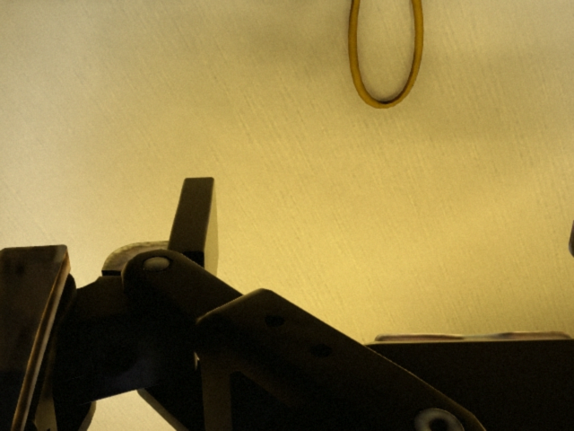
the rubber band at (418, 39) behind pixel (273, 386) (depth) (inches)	5.7
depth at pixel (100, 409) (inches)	12.3
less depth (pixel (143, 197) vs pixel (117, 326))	pixel (117, 326)
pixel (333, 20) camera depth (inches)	9.1
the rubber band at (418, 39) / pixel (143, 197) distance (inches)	4.6
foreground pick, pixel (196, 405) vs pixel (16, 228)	pixel (196, 405)
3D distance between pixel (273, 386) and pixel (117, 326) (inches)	1.3
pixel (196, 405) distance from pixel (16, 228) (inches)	7.0
